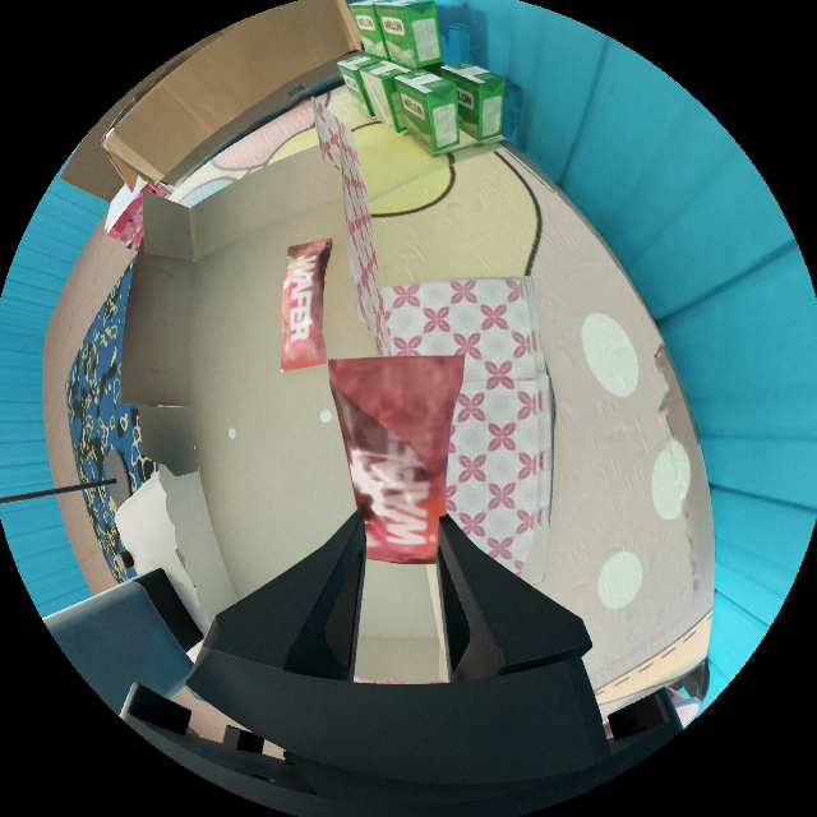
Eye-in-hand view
Q1. How far is the drink carton at (x=382, y=79) in front of your fingers, counting only the gripper's forward direction?
A1. 0.135 m

Q2. What direction, left or right, puts the gripper in line with the drink carton at (x=382, y=79)?
A2. left

